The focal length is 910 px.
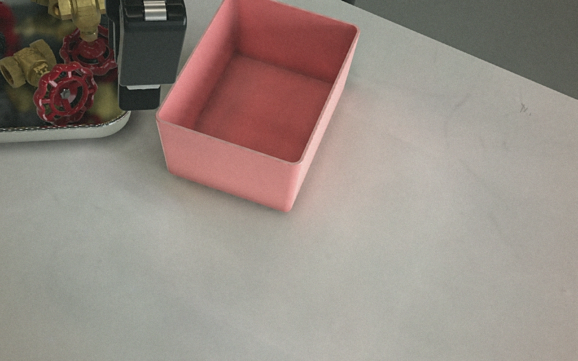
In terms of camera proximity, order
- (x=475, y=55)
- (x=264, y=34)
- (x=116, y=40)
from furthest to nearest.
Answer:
(x=475, y=55)
(x=264, y=34)
(x=116, y=40)

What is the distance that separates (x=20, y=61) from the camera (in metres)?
0.677

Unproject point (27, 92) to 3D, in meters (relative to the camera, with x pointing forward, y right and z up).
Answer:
(0.692, -0.199, 0.067)

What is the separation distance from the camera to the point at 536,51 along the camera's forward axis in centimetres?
179.8

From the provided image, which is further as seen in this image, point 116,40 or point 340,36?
point 340,36

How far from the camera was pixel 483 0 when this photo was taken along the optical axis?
6.138ft

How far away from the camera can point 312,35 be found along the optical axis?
68.8 centimetres

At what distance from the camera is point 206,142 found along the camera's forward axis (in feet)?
1.984

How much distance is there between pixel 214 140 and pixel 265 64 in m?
0.145

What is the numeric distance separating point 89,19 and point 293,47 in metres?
0.155

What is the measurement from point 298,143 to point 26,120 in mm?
204

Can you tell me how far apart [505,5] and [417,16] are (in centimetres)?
19.0

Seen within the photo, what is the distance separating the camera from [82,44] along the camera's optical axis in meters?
0.706

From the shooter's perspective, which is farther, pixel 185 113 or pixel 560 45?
pixel 560 45

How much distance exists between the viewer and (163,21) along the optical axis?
1.272 feet

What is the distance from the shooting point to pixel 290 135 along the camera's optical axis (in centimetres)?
68.5

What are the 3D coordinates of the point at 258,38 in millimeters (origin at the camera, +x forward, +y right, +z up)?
(708, -24, 111)
